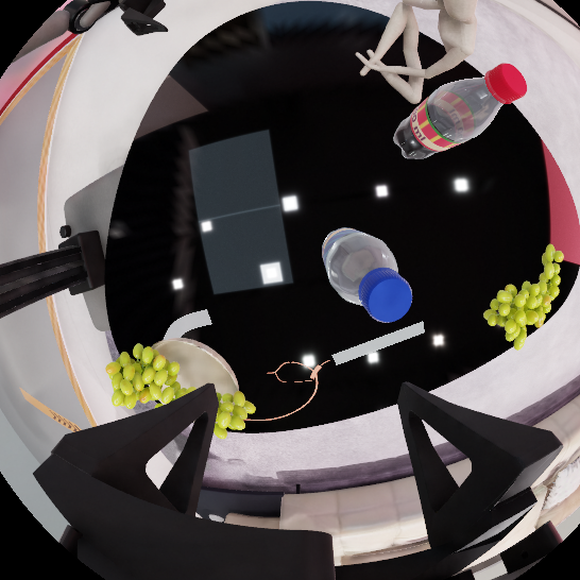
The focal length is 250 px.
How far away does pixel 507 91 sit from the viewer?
3.51 inches

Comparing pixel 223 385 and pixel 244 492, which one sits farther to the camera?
pixel 244 492

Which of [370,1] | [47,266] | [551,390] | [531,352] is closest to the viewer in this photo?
[47,266]

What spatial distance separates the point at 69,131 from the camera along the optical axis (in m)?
0.660

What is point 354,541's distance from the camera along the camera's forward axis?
74.9 cm

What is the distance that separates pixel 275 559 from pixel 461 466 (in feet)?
4.946

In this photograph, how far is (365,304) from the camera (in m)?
0.144

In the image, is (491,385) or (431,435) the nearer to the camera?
(491,385)

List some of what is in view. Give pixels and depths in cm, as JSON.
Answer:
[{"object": "green grapes", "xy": [152, 364], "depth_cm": 38.1}, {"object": "cola bottle", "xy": [466, 113], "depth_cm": 13.9}]

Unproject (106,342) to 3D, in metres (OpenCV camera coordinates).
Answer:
(-0.837, 0.249, 0.930)

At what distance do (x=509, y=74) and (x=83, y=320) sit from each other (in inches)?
56.57

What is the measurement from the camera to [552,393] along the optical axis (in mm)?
868

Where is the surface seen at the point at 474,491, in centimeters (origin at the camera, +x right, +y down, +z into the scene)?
(5.0, 5.9, 4.2)

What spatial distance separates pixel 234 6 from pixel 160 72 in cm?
37.7

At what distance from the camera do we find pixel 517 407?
2.937 ft

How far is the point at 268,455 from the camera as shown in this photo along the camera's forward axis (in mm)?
1034

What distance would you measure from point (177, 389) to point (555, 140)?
61.28 inches

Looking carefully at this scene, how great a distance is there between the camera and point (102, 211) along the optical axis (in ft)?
1.839
